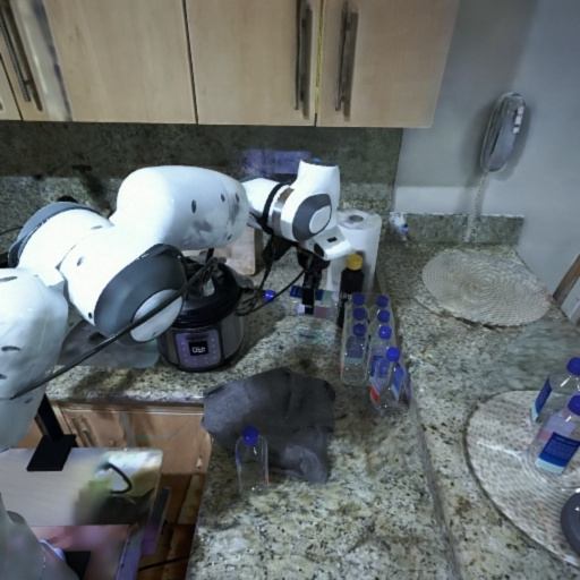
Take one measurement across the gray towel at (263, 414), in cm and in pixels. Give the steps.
True span: about 32.4 cm
Edges: (204, 398), (330, 433)
Apparent span = sqrt((330 - 204)^2 + (433 - 398)^2) = 131 px
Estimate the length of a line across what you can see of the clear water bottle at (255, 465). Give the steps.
True span: about 5.7 cm
Edges: (236, 466), (267, 465)
Apparent span = sqrt((267 - 236)^2 + (466 - 465)^2) = 31 px
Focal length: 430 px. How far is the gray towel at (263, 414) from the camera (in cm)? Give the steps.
Depth = focal length * true span / apparent span = 430 * 32.4 / 131 = 106.4 cm
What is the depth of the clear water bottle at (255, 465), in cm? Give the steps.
Depth = focal length * true span / apparent span = 430 * 5.7 / 31 = 79.1 cm
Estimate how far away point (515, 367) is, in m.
1.020
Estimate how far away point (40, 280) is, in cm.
43.5
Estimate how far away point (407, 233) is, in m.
1.489
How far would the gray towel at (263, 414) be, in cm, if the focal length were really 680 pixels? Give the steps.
Depth = focal length * true span / apparent span = 680 * 32.4 / 131 = 168.2 cm
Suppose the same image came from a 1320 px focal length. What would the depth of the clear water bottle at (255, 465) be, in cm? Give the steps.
Depth = focal length * true span / apparent span = 1320 * 5.7 / 31 = 242.7 cm
